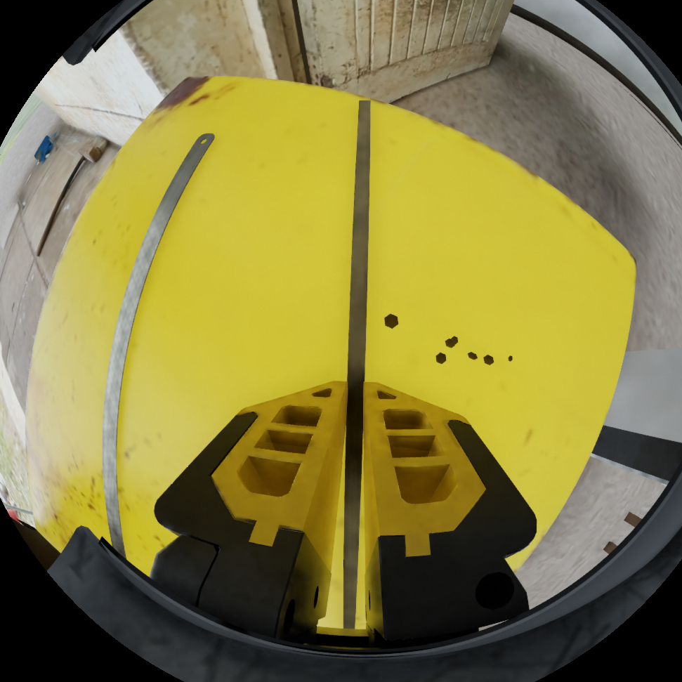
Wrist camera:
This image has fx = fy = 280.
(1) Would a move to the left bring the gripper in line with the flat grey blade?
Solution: yes
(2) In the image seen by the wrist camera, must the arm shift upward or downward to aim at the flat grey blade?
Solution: up
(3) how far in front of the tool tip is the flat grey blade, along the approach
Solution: approx. 9 mm
